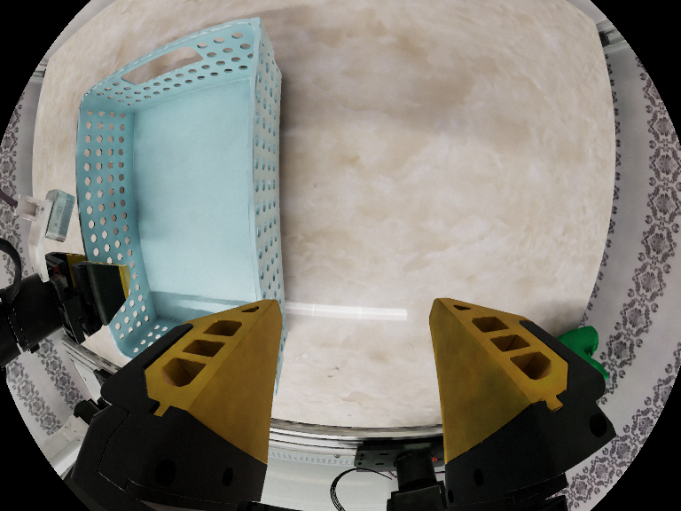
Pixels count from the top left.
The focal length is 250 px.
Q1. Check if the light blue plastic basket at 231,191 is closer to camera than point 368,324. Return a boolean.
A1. true

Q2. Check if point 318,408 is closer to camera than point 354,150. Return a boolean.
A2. false

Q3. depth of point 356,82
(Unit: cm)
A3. ~18.3 centimetres

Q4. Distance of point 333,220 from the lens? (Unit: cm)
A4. ~22.2 centimetres

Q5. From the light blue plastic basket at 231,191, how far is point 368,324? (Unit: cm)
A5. ~19.3 centimetres

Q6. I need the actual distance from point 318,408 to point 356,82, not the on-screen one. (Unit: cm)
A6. ~38.9 centimetres

